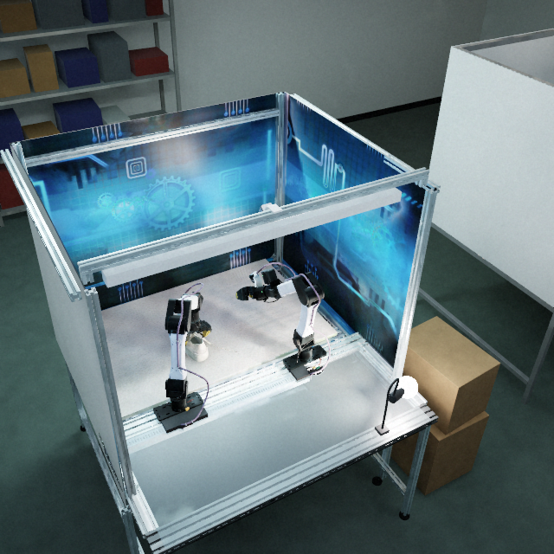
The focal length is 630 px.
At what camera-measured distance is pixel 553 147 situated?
9.779ft

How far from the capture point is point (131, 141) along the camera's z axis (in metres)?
2.695

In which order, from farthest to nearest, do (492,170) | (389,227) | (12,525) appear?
(492,170) > (12,525) > (389,227)

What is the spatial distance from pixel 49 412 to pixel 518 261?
2.723 meters

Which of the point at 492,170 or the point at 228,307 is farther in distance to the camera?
the point at 492,170

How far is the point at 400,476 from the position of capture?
10.707 feet

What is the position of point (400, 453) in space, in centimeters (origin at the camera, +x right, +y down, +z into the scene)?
(63.9, 91.2, 326.1)

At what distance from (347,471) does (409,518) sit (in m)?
0.389

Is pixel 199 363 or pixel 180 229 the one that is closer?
pixel 199 363

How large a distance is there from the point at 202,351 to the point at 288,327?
453 millimetres

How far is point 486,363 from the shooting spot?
2876 mm

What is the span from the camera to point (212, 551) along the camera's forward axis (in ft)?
9.566

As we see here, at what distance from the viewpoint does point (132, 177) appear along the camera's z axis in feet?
9.263

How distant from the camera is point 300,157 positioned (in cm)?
302.5

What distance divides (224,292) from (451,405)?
1.239m

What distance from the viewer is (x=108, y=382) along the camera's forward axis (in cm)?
193.8

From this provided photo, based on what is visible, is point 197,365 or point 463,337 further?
point 463,337

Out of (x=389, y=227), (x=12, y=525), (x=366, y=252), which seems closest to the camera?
(x=389, y=227)

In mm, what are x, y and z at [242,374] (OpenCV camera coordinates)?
(-153, 435, 2810)

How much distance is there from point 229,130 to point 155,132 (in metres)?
0.370

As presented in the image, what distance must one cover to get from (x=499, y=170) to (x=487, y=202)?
8.01 inches

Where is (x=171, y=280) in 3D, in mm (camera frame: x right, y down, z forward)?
(-543, 16, 3251)

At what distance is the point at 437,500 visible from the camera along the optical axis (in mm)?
3153
